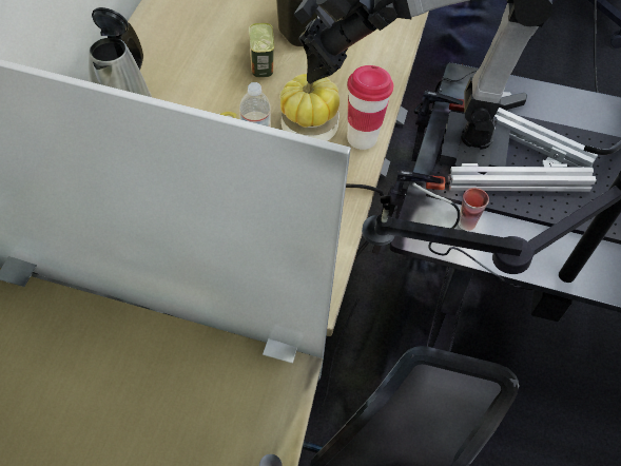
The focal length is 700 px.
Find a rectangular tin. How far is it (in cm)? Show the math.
Location: (258, 53)
Opposite edges: (261, 23), (261, 76)
Apparent span = 76 − 23 = 53 px
Physical span ≈ 12.5 cm
Distance from the camera = focal length × physical span / apparent span = 700 × 12.5 / 53 = 165.1 cm
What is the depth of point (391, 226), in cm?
113.3
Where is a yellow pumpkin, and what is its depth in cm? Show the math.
Location: (309, 108)
Opposite edges: (280, 100), (339, 100)
Apparent span = 339 − 280 = 59 px
Physical span ≈ 12.8 cm
Distance from the camera = focal length × physical span / apparent span = 700 × 12.8 / 59 = 151.9 cm
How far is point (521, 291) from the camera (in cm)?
225.3
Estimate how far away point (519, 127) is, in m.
1.582
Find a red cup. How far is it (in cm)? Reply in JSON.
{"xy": [470, 202], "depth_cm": 147.8}
